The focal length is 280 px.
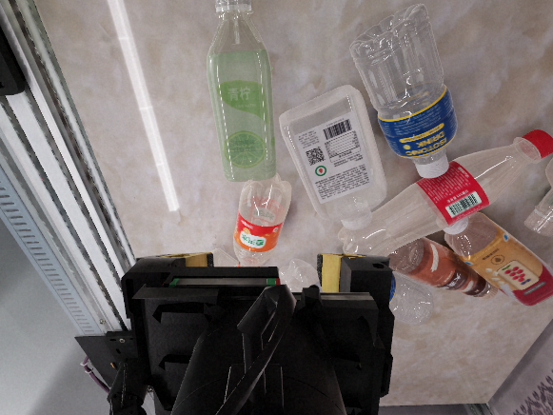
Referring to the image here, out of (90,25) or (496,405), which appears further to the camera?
(496,405)

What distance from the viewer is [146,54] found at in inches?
10.41

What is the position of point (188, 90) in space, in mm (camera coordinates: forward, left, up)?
(284, 92, 123)

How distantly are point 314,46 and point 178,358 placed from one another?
0.911 feet

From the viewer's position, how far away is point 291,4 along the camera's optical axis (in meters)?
0.247

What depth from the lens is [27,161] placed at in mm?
322

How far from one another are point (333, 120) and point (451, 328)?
48.5 cm

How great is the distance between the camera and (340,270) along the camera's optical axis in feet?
0.503

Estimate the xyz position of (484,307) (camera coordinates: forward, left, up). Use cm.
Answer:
(49.3, -35.8, -17.2)

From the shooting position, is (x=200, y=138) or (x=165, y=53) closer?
(x=165, y=53)

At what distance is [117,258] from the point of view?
16.18 inches

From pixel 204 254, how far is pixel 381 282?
110 mm

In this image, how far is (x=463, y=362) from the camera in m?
0.587

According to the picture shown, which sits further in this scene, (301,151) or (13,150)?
(13,150)

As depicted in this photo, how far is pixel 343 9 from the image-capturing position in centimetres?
25.1

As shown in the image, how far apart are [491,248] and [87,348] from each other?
2.225 ft

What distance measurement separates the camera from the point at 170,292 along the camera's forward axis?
0.362 feet
